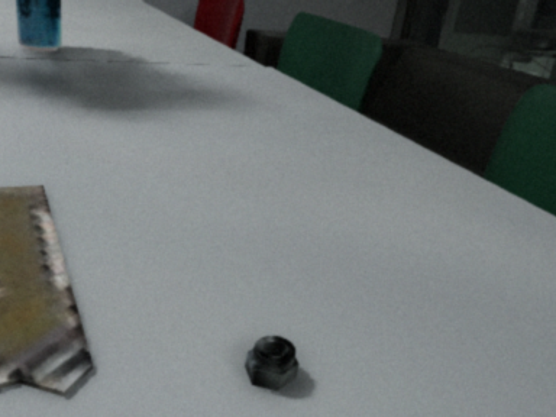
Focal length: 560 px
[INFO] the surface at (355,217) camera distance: 44.3 cm
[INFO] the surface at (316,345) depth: 29.0 cm
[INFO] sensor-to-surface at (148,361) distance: 26.0 cm
